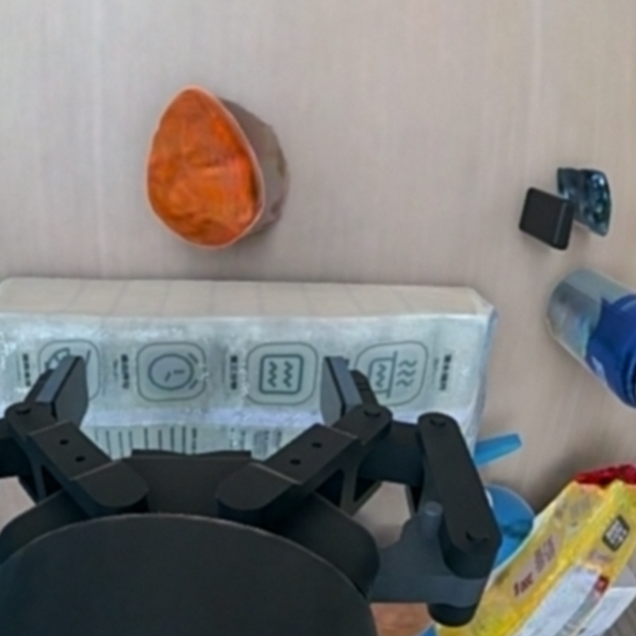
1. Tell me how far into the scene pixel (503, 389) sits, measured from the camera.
around 428mm
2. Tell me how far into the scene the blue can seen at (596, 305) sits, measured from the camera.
around 346mm
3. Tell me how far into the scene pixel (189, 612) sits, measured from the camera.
around 62mm
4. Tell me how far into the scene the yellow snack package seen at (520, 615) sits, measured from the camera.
around 364mm
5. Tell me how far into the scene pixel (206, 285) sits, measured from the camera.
around 348mm
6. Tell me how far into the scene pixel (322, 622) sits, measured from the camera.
around 70mm
